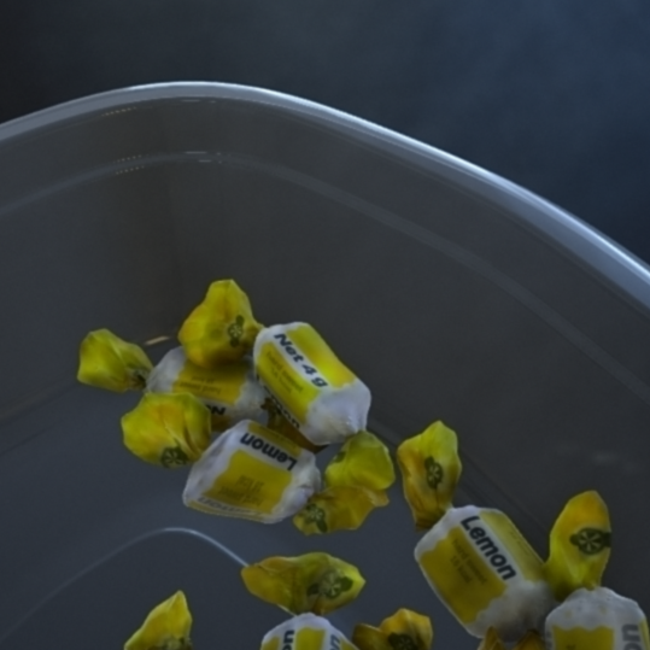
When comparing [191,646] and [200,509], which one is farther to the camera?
[200,509]

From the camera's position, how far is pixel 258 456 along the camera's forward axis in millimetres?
180

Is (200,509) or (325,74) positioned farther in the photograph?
(325,74)

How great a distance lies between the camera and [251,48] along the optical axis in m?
0.30

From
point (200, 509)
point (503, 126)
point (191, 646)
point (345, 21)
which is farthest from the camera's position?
point (345, 21)

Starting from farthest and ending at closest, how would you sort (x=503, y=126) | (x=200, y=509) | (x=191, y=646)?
(x=503, y=126), (x=200, y=509), (x=191, y=646)

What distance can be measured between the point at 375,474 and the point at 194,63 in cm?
16.2

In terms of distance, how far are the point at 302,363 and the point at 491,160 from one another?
0.10 meters

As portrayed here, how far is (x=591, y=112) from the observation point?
0.894 feet

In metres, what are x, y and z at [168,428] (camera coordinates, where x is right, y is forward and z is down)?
(-0.029, 0.186, 0.019)

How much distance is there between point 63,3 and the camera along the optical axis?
12.55 inches

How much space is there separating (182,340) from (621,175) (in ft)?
0.41

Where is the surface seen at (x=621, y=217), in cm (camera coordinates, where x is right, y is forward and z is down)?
(7.2, 24.2, -2.6)

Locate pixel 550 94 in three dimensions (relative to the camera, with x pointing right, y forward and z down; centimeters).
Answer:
(6.3, 27.9, -6.5)

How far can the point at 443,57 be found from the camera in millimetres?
293

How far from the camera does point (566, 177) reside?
9.95 inches

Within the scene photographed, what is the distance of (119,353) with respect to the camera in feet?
0.66

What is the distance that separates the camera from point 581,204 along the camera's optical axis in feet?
0.81

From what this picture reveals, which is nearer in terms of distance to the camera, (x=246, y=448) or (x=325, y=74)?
(x=246, y=448)

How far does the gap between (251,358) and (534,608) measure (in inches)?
2.88

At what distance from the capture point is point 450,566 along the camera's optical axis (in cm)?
16.2

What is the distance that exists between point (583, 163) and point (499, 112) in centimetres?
3.0
